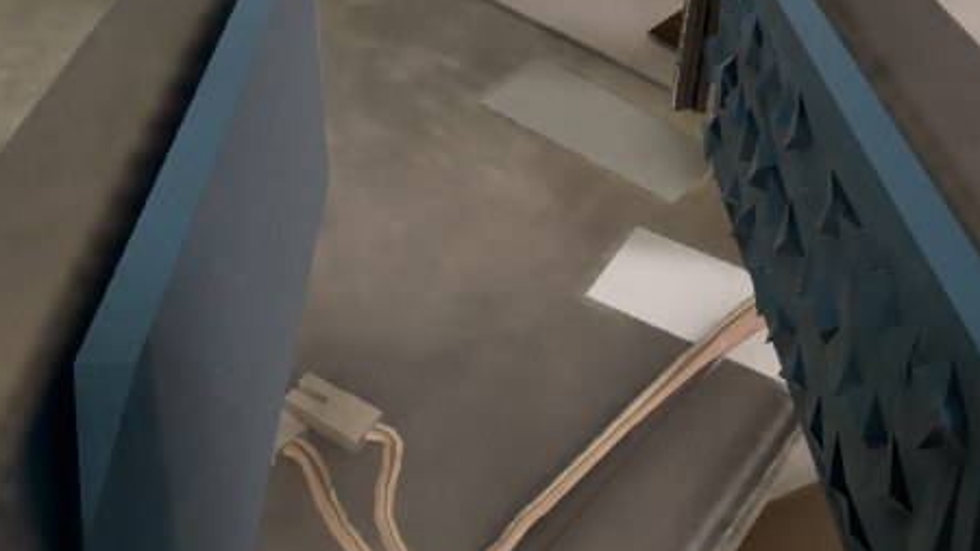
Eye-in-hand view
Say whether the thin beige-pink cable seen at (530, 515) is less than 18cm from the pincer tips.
Yes
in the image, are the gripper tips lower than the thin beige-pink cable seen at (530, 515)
No
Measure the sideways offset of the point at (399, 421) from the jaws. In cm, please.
Left 1.4cm
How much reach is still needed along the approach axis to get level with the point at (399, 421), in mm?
78mm
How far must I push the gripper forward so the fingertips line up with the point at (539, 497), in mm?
61mm
